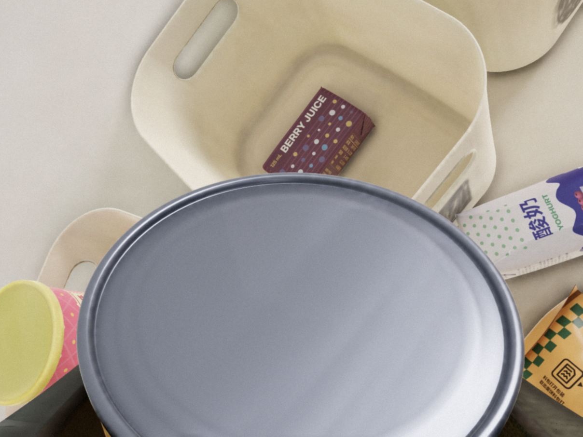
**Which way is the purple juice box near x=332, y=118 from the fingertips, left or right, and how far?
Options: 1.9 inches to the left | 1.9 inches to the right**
1.9 inches to the right

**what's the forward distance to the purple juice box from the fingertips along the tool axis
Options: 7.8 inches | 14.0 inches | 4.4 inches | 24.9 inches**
14.0 inches

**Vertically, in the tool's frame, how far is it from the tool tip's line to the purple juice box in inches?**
0.4 inches up

